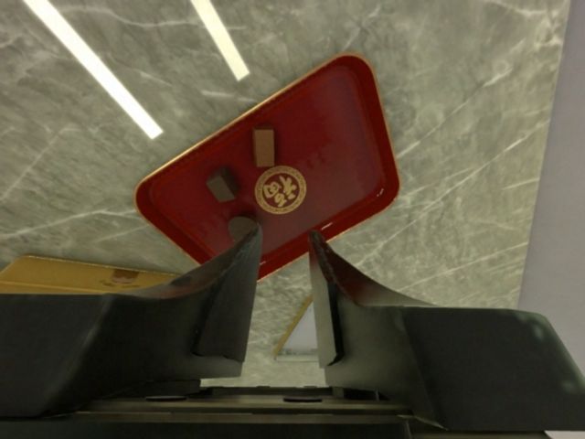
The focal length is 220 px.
(1) Would the tool's pointing direction hit within 4 cm of the brown rectangular chocolate located at (x=266, y=144)?
Solution: yes
(2) Lateral shift needed to align the end effector with the surface at (x=54, y=244)? Measure in centimeters.
Solution: left by 23.1
(3) How far are the fingers' ends from the surface at (x=77, y=197)? Measure in centimeters. Digits only.
Solution: 20.3
(4) Estimate the distance between the fingertips and the surface at (x=322, y=28). Measure in centimeters. Digits only.
Solution: 16.4
(5) How far does the arm still need to advance before the fingertips are even with the brown rectangular chocolate located at (x=266, y=144)? Measure in centimeters. Digits only.
Solution: 9.4
